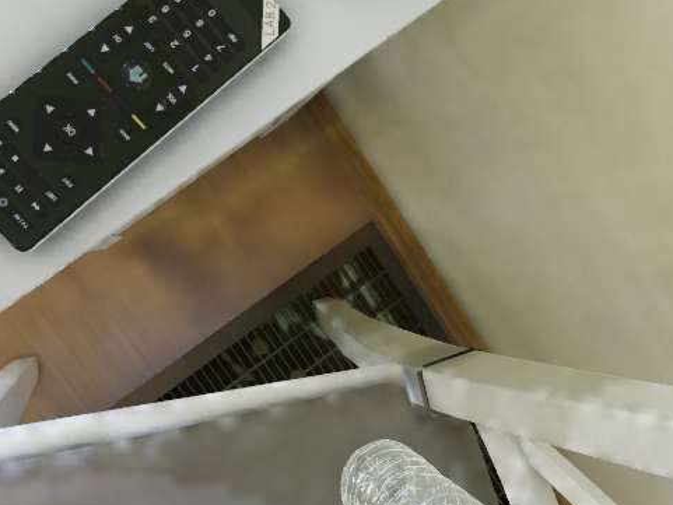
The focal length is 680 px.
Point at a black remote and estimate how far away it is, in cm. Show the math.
Location: (87, 148)
Endpoints: (71, 43), (156, 144)
Apparent size = √((156 - 71)² + (144 - 43)²) = 132 px
Real size ≈ 5.5 cm
Depth = focal length × real size / apparent size = 680 × 5.5 / 132 = 28.3 cm
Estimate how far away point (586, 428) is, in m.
0.382
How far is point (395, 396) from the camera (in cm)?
51.3
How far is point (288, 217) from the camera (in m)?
0.996
